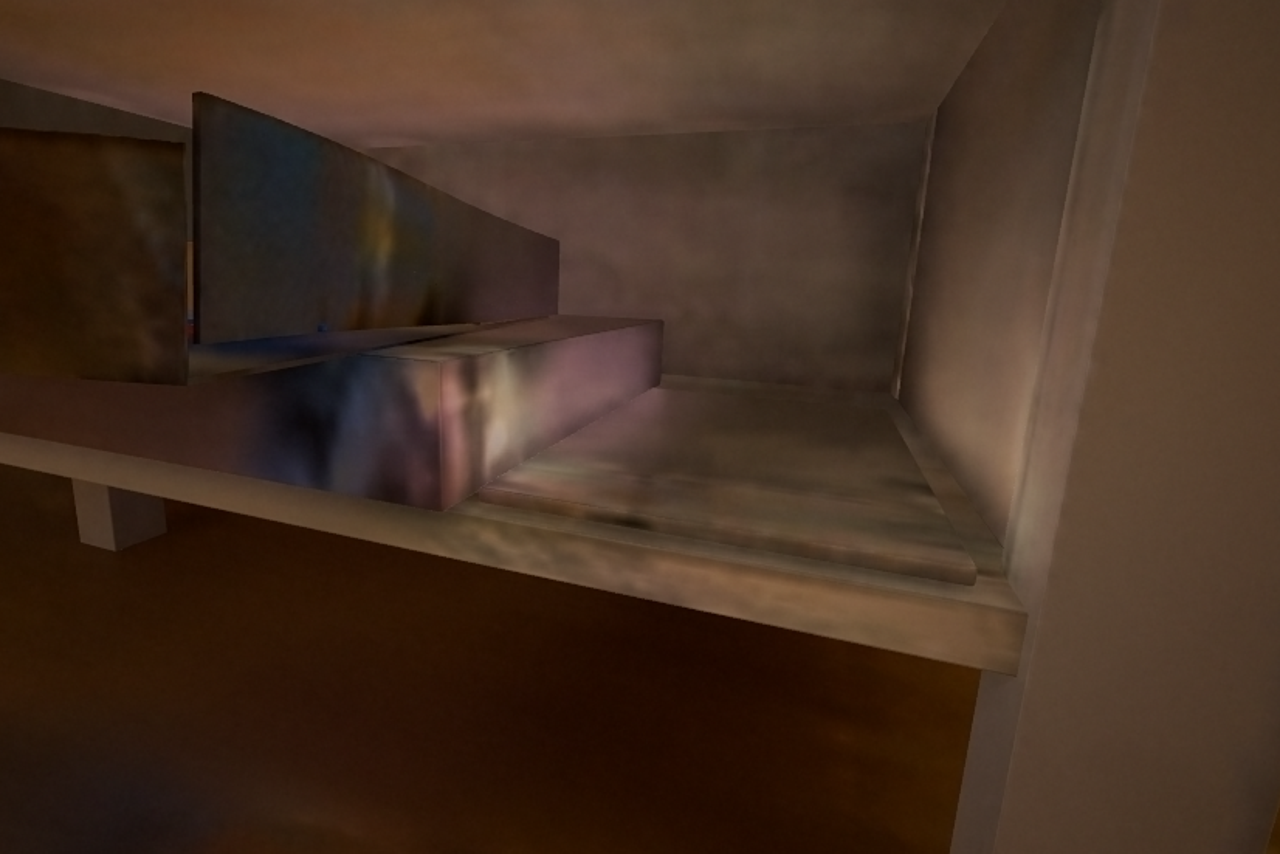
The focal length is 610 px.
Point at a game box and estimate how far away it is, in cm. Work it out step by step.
Location: (103, 268)
Endpoints: (179, 142), (179, 385)
Apparent size = 385 - 142 = 243 px
Actual size ~ 4.5 cm
Depth = focal length * actual size / apparent size = 610 * 4.5 / 243 = 11.3 cm
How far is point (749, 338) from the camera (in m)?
0.458
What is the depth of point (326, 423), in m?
0.187
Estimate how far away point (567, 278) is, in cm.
49.9
